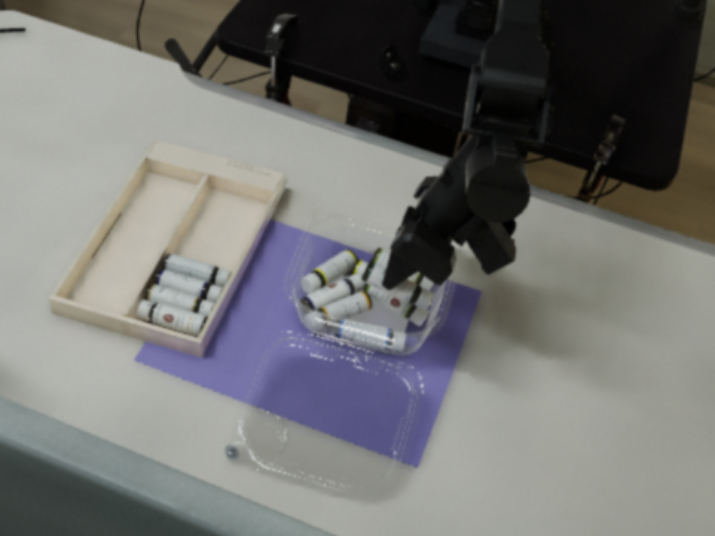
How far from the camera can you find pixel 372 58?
1.385 metres

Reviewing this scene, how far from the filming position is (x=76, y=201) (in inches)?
45.52

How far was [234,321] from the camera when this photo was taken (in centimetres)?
105.8

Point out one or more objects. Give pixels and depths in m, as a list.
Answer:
- wooden tray [213, 189]: 1.190 m
- white bottle [409, 296]: 1.004 m
- clear container [351, 426]: 0.962 m

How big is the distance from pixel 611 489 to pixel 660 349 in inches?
8.16

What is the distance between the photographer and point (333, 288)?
107.3 cm

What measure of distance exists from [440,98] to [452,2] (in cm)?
19.5

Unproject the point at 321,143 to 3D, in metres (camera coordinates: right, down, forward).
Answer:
(-0.049, -0.171, 1.280)

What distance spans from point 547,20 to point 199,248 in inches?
27.92

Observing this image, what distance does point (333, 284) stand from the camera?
1.080 m

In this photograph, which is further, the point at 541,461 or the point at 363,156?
the point at 363,156

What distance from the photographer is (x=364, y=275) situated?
3.297 feet

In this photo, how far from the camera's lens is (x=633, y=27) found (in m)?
1.527

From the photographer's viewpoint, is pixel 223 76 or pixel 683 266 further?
pixel 223 76

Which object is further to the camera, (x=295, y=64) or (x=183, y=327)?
(x=295, y=64)

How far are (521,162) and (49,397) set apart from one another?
534mm

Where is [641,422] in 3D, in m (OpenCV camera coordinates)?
(0.309, 0.168, 1.034)

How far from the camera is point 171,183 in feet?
3.906
